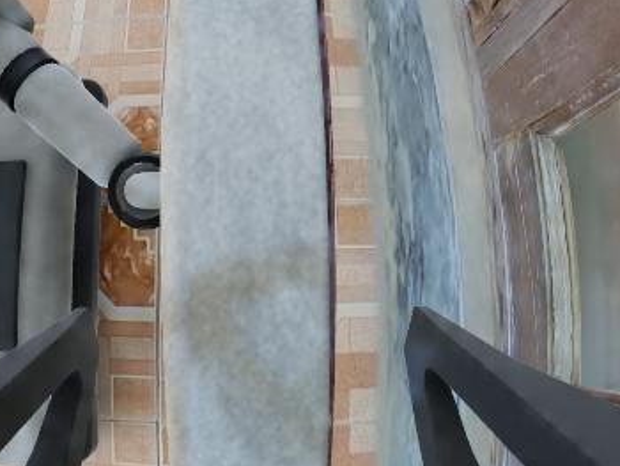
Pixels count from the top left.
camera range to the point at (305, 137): 0.13 m
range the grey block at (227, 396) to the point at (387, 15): 0.59 m
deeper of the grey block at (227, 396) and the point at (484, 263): The point at (484, 263)
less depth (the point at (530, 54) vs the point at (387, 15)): The point at (530, 54)
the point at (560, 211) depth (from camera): 0.34 m
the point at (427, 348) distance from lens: 0.10 m
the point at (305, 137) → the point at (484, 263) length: 0.36 m
